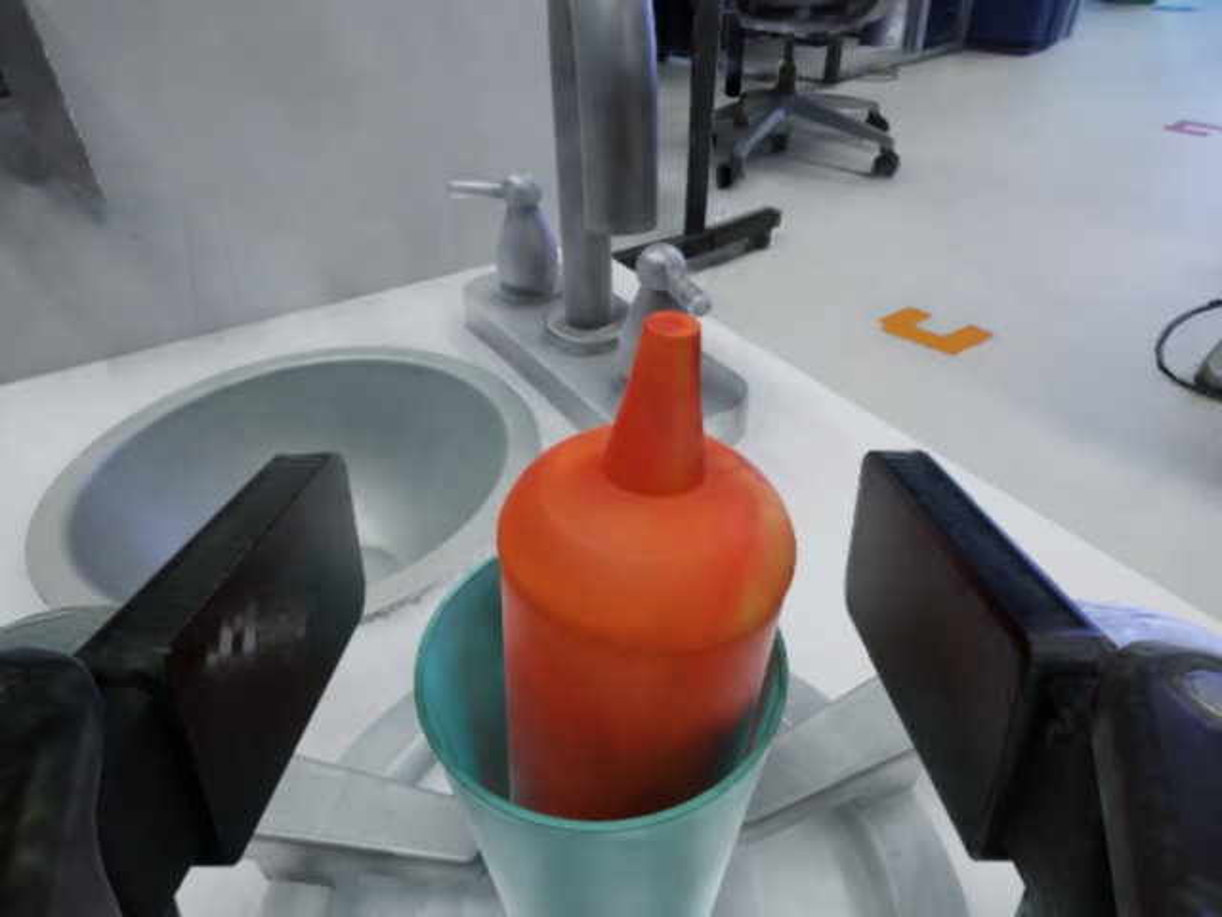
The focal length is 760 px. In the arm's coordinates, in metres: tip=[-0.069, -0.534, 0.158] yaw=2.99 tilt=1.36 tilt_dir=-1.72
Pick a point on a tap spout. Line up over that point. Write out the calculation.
Tap spout: at (602, 79)
Going straight down, the gripper lands at: (611, 834)
Error right in the picture ≈ 0.001 m
Error up in the picture ≈ 0.121 m
Picture right, in the arm's axes = (cos(yaw), sin(yaw)) = (cos(2.99), sin(2.99)) = (-0.989, 0.151)
Picture up, in the arm's axes = (-sin(yaw), cos(yaw)) = (-0.151, -0.989)
Move = error right · picture right + error up · picture up = 0.001 · (-0.989, 0.151) + 0.121 · (-0.151, -0.989) = (-0.019, -0.120) m
Target = tip + move = (-0.069, -0.534) + (-0.019, -0.120) = (-0.088, -0.654) m
Length of the move = √((-0.019)² + (-0.120)²) = 0.121 m
Lined up to begin with (within 0.02 m)? 0.121 ≥ 0.02, so no
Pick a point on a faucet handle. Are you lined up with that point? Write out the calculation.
Faucet handle: at (522, 190)
Going straight down, the gripper lands at: (611, 834)
Error right in the picture ≈ -0.035 m
Error up in the picture ≈ 0.242 m
Picture right, in the arm's axes = (cos(yaw), sin(yaw)) = (cos(2.99), sin(2.99)) = (-0.989, 0.151)
Picture up, in the arm's axes = (-sin(yaw), cos(yaw)) = (-0.151, -0.989)
Move = error right · picture right + error up · picture up = -0.035 · (-0.989, 0.151) + 0.242 · (-0.151, -0.989) = (-0.002, -0.245) m
Target = tip + move = (-0.069, -0.534) + (-0.002, -0.245) = (-0.071, -0.779) m
Length of the move = √((-0.002)² + (-0.245)²) = 0.245 m
Lined up (within 0.02 m)? 0.245 ≥ 0.02, so no
